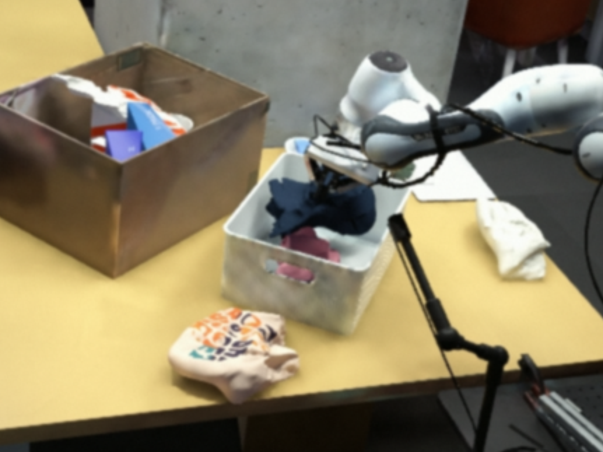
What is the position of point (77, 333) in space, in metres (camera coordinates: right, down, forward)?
(-0.413, 0.199, 2.192)

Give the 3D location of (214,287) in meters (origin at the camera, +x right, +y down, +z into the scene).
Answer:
(-0.174, 0.123, 2.378)

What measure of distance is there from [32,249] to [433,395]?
1.391 metres

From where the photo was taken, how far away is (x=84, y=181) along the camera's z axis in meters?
2.290

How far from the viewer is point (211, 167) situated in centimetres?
248.2

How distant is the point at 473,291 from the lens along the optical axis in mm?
2489

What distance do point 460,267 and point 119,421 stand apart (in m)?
0.880

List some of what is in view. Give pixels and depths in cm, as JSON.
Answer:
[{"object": "cream shirt", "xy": [209, 353], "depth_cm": 209.4}, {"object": "white towel", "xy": [507, 237], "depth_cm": 255.9}]

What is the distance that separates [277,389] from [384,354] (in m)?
0.243

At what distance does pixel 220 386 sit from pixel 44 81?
815 millimetres

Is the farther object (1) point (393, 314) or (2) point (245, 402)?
(1) point (393, 314)

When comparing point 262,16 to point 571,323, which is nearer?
point 571,323

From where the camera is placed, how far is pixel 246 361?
2079 mm

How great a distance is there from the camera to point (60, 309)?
224.7 cm

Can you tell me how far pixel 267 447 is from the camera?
120.05 inches

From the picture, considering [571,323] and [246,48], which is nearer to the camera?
[571,323]

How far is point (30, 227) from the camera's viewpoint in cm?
244.2

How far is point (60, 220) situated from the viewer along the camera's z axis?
237.6 centimetres
